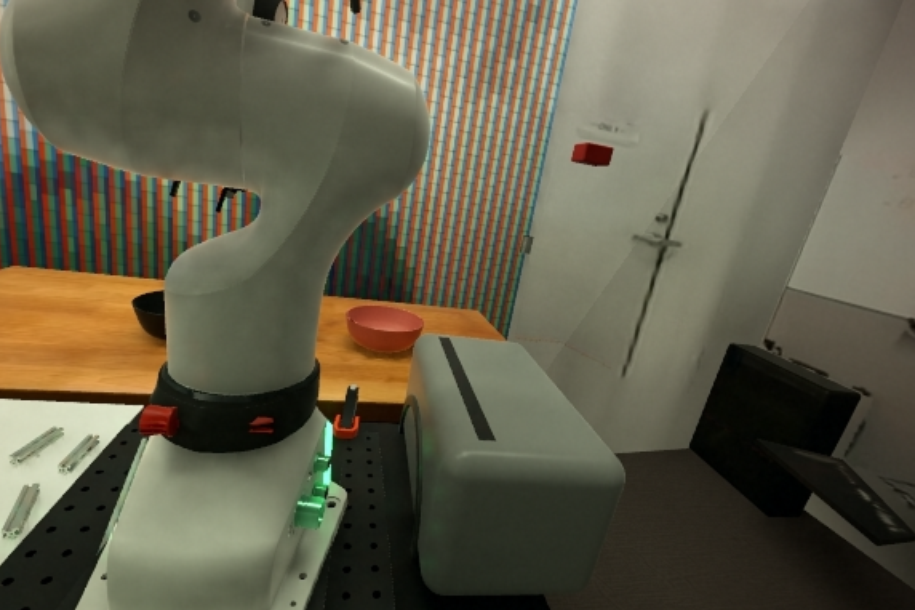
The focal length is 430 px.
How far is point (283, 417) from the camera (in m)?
0.314
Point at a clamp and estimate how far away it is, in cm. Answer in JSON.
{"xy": [344, 425], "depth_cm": 56.5}
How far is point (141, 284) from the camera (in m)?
1.059
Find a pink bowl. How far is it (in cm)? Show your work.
Location: (400, 337)
Endpoints: (347, 329), (422, 329)
Size in pixels = 422 - 347 = 75 px
Real size ≈ 15.5 cm
Distance = focal length * real size / size in pixels = 430 * 15.5 / 75 = 88.9 cm
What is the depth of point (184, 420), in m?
0.287
